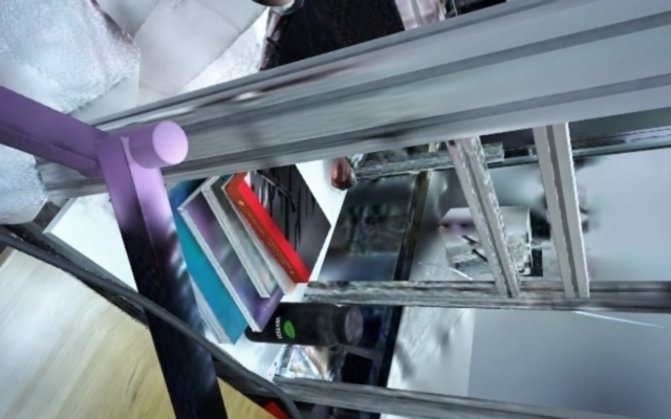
In camera coordinates, the stacked book seen at (x=228, y=215) has a depth of 0.723 m.
In camera coordinates, the purple book seen at (x=256, y=307) has a depth of 0.799 m.
In camera coordinates, point (x=190, y=380) has a depth of 0.275 m.
In camera coordinates, point (x=338, y=309) has a depth of 0.817 m.
In camera coordinates, point (x=213, y=251) has a depth of 0.721 m.
In camera coordinates, point (x=382, y=163) has a depth of 1.337 m.
From the camera's viewpoint, the closer of point (x=69, y=402) and point (x=472, y=266) is point (x=69, y=402).
